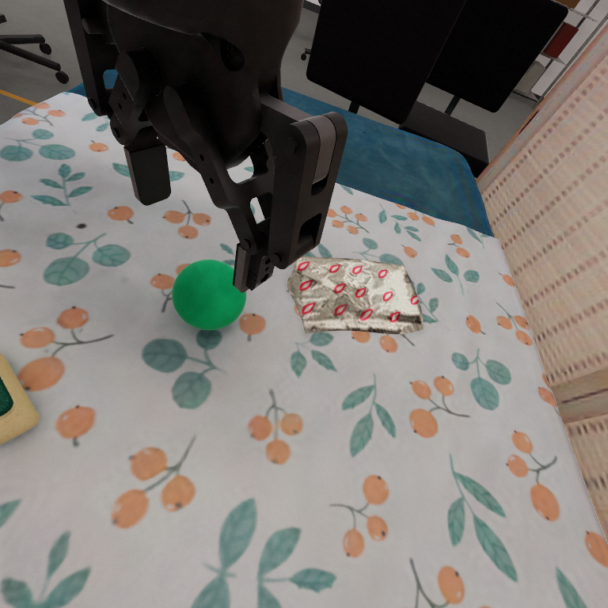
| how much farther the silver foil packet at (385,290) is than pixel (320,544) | 14.9 cm |
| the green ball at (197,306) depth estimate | 23.2 cm |
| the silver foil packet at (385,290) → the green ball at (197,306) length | 22.2 cm |
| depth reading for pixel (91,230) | 30.3 cm |
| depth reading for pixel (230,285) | 24.1 cm |
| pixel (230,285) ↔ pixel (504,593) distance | 31.3 cm |
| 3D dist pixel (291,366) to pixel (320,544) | 13.3 cm |
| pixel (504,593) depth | 21.8 cm |
